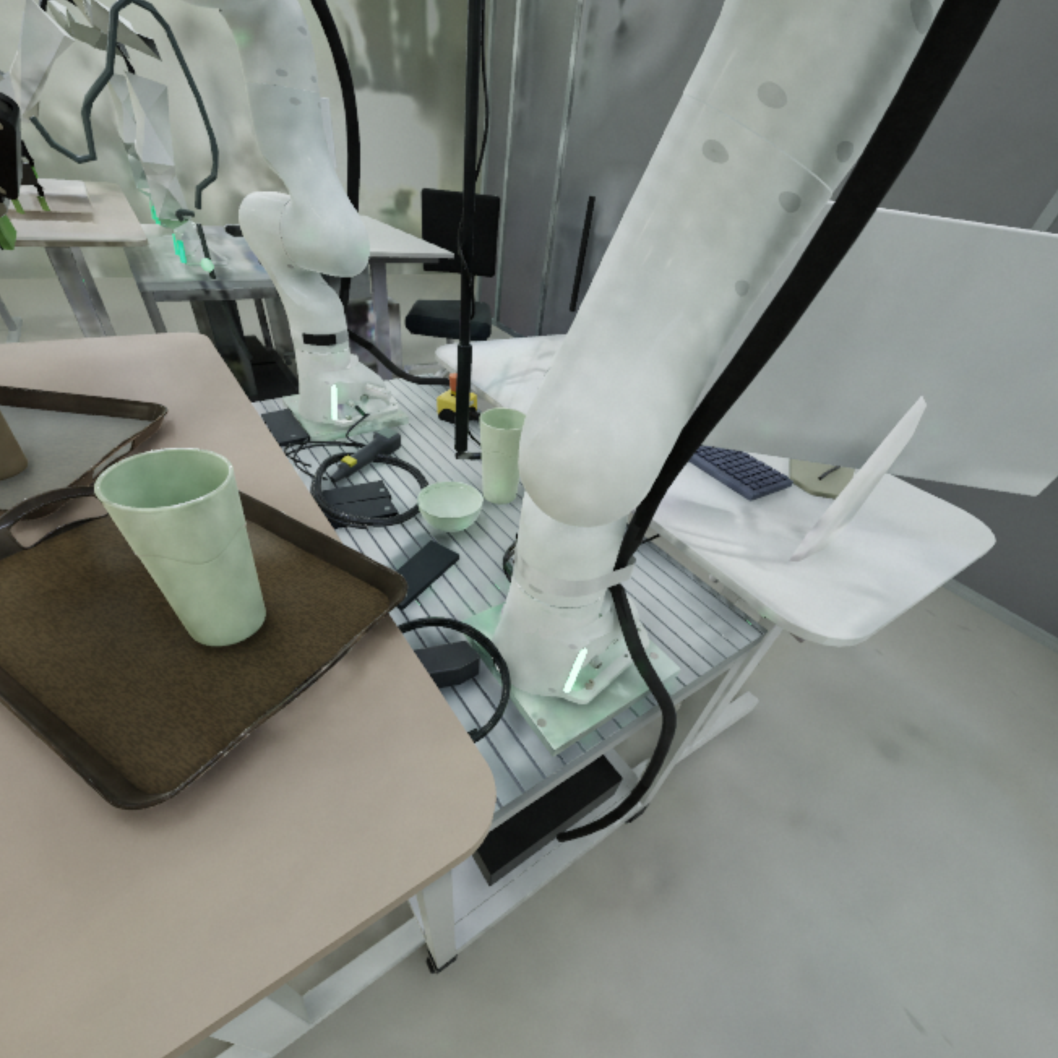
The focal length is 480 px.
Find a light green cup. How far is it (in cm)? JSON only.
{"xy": [158, 500], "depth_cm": 39.9}
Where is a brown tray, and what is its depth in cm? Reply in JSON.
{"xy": [120, 649], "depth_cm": 43.2}
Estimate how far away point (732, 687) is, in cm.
118.1
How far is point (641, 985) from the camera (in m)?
1.015
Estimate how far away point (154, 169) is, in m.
1.717
